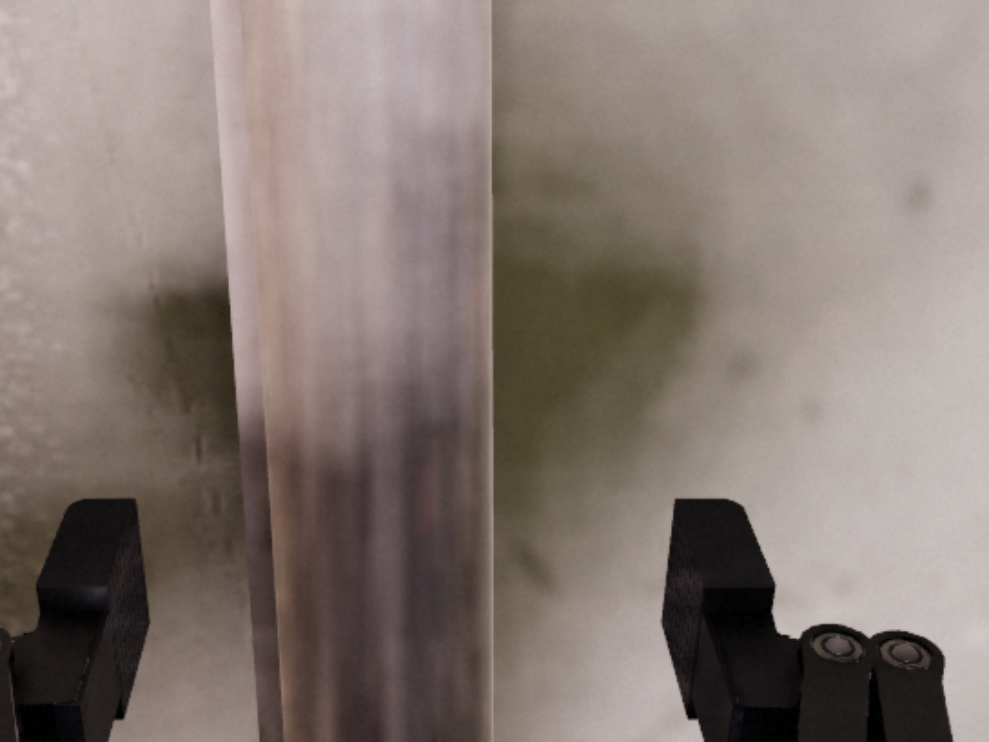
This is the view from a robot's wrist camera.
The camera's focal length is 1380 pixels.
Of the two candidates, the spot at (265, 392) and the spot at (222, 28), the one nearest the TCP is the spot at (265, 392).
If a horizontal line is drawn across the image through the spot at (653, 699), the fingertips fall above it.
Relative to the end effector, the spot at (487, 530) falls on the right.
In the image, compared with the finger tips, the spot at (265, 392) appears higher.
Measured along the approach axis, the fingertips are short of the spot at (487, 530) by 24 mm.
